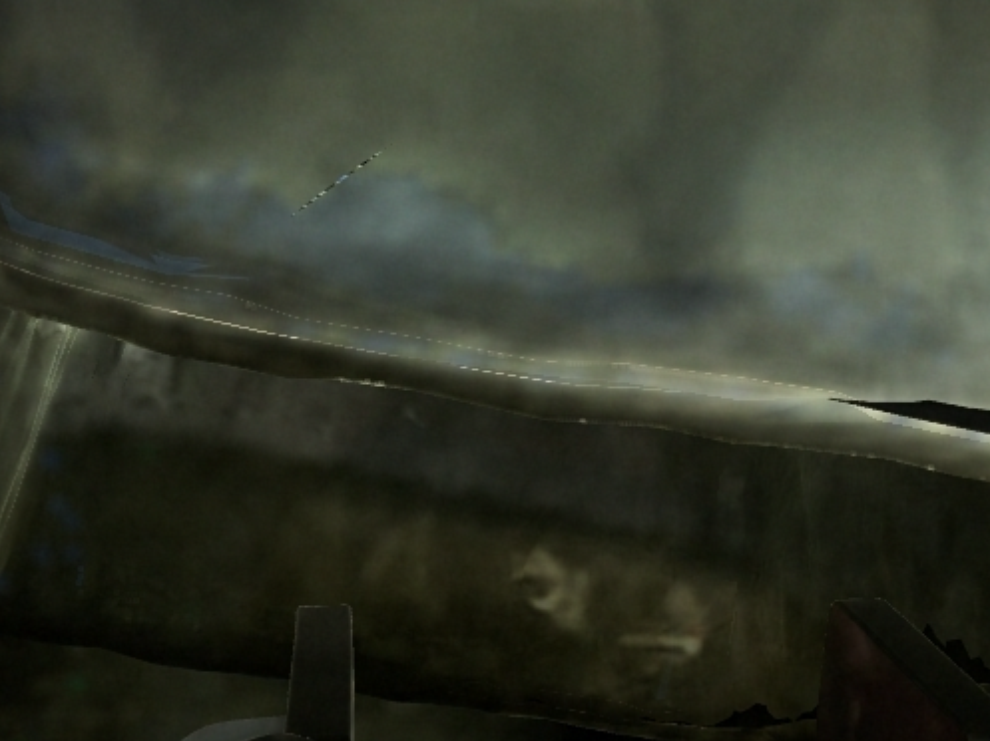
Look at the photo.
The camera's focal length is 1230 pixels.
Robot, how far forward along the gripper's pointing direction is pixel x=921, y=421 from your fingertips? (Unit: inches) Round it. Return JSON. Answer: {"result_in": 2}
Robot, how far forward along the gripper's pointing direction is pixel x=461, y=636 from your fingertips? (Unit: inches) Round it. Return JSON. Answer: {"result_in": 14}
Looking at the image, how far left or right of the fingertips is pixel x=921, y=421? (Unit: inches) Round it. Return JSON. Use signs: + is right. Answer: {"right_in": 3}
